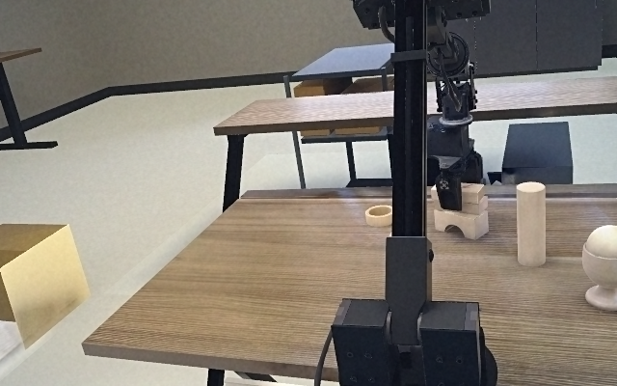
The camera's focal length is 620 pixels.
Looking through the camera, the flat wooden block seen at [468, 196] is about 77.4 cm away.
Along the camera's viewing axis, point [387, 256] is 40.1 cm out.
The estimated depth of the wooden arch block seen at [461, 220] from the camera is 78.2 cm.
